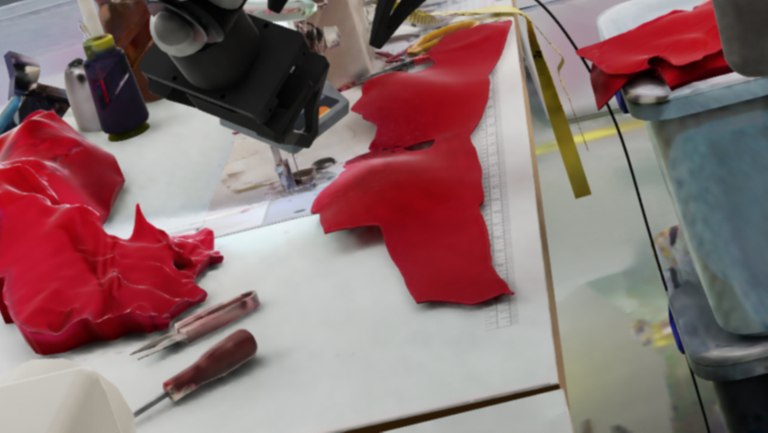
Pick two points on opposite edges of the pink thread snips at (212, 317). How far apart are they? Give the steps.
Real size ≈ 9.1 cm
Edges: (150, 349), (257, 295)
Apparent size = √((257 - 150)² + (349 - 295)²) = 120 px
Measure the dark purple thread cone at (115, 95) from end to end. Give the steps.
Real size ≈ 11.7 cm
Edges: (96, 35), (130, 138)
Apparent size = √((130 - 96)² + (138 - 35)²) = 108 px
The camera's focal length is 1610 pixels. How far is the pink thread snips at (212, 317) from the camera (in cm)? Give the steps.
Distance from the camera = focal length × real size / apparent size = 1610 × 9.1 / 120 = 122.1 cm
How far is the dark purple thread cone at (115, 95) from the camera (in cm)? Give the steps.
Distance from the camera = focal length × real size / apparent size = 1610 × 11.7 / 108 = 174.4 cm
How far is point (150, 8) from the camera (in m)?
0.963
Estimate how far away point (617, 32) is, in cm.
200.7
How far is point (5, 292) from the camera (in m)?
1.304
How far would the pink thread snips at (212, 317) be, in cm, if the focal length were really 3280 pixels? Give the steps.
Distance from the camera = focal length × real size / apparent size = 3280 × 9.1 / 120 = 248.7 cm
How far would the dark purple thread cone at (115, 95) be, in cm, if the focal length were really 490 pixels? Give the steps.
Distance from the camera = focal length × real size / apparent size = 490 × 11.7 / 108 = 53.1 cm
